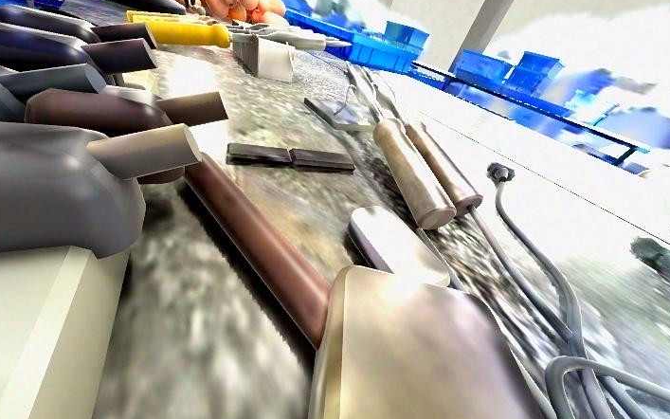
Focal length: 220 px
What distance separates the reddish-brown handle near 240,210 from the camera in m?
0.101

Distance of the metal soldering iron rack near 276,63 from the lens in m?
0.361

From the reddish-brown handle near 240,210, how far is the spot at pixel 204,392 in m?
0.067

